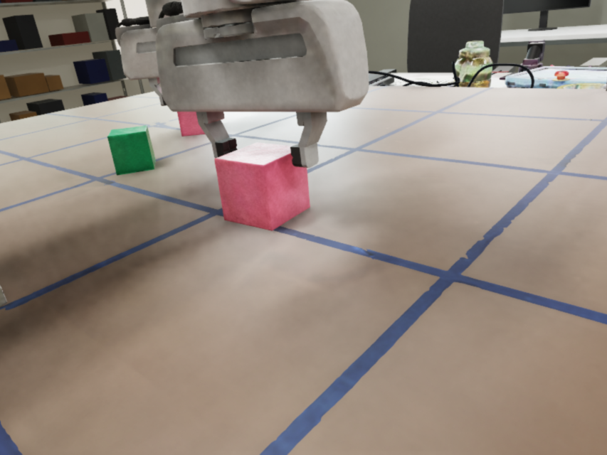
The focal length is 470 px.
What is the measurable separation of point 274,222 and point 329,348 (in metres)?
0.17

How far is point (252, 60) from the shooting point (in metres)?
0.36

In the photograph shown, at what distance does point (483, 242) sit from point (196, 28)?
281mm

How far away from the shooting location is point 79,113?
1.17 m

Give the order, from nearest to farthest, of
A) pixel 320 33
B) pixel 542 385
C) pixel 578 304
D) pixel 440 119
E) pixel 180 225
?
pixel 542 385, pixel 578 304, pixel 320 33, pixel 180 225, pixel 440 119

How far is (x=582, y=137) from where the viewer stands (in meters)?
0.57

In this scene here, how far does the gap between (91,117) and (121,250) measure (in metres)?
0.81

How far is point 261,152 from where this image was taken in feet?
1.38

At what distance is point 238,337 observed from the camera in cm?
27.6

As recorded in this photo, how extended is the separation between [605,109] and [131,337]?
0.72m

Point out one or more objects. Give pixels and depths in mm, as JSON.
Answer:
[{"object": "green cube", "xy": [128, 149], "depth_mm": 609}, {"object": "pink cube", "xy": [260, 173], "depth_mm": 389}]

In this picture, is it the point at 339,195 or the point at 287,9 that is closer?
the point at 287,9

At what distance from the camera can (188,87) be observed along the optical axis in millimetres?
408

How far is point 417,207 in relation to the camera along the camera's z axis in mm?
424

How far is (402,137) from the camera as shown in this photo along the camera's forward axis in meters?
0.65

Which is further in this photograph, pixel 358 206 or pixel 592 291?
pixel 358 206

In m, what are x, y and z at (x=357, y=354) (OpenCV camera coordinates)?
(0.029, 0.068, 0.252)

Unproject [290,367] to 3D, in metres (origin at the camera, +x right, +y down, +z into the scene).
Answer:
(-0.007, 0.074, 0.247)
